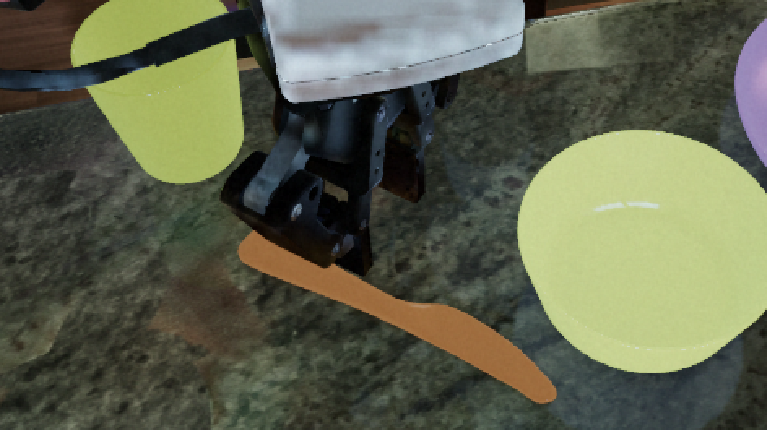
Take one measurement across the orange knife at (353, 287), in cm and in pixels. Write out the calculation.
True size ≈ 16.5 cm
Edge pixels: (247, 236), (548, 380)
Size in the image = √((548 - 247)² + (380 - 236)²) = 334 px
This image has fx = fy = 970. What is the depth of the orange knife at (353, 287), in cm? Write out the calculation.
Distance = focal length · true size / size in the image = 970 · 16.5 / 334 = 47.9 cm
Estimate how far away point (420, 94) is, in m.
0.378
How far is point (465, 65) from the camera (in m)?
0.246
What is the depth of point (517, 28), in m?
0.244
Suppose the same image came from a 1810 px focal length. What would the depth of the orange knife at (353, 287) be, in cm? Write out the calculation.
Distance = focal length · true size / size in the image = 1810 · 16.5 / 334 = 89.4 cm
